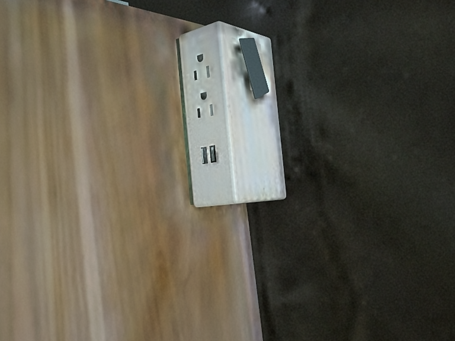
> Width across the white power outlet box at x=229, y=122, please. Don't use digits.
Three inches
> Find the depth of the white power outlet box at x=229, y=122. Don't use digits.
Sixteen inches
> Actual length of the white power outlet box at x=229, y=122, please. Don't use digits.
Five inches
